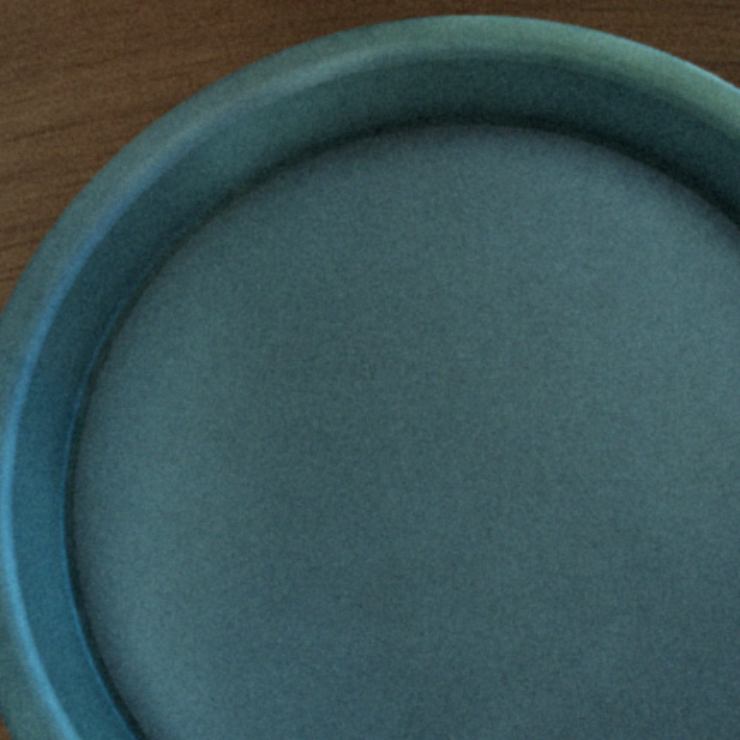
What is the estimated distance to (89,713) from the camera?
0.051 meters

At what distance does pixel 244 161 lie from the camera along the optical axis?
66 mm

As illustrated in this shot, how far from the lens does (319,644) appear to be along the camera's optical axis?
0.054 metres

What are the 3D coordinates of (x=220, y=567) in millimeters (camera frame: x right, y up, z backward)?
(-10, -13, -57)

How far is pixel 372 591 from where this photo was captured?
0.180 ft

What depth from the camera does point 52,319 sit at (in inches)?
2.28

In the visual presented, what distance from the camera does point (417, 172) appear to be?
6.6 cm

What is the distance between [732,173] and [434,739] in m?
0.044

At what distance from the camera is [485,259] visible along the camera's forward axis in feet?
0.205

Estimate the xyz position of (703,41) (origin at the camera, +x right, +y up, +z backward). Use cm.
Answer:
(5.0, 5.3, -12.5)

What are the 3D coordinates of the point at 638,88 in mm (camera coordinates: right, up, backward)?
(19, 21, -59)

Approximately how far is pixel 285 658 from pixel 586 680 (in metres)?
0.019

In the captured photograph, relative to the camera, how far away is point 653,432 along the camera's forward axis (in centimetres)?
5.7

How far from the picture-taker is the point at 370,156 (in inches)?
2.63

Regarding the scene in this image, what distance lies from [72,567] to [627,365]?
0.133ft
